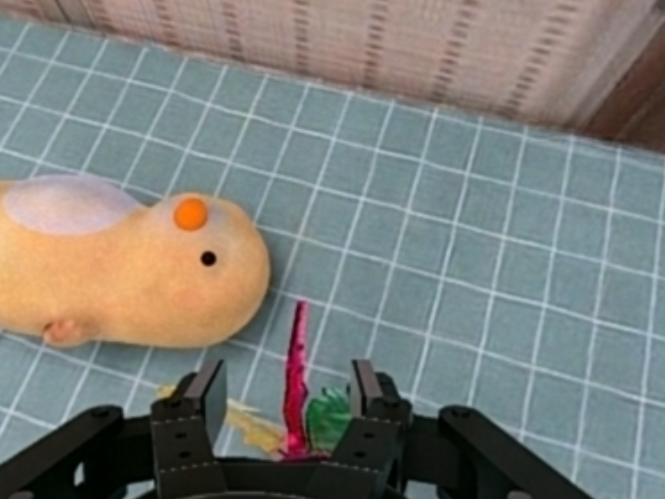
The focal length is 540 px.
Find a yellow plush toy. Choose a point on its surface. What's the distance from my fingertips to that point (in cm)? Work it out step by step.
Where the fingertips would meet: at (287, 390), depth: about 19.5 cm
Yellow plush toy: at (188, 270), depth: about 32.5 cm
Ahead = object depth - fingertip depth = 32.5 - 19.5 = 13.0 cm
Right of the fingertips: about -6.6 cm
Down from the fingertips: about -3.9 cm
Straight-line distance = sqrt(ahead^2 + right^2 + down^2) = sqrt(13.0^2 + (-6.6)^2 + (-3.9)^2) = 15.1 cm
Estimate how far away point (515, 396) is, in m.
0.383
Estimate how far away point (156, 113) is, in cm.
46.7
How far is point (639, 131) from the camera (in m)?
0.463
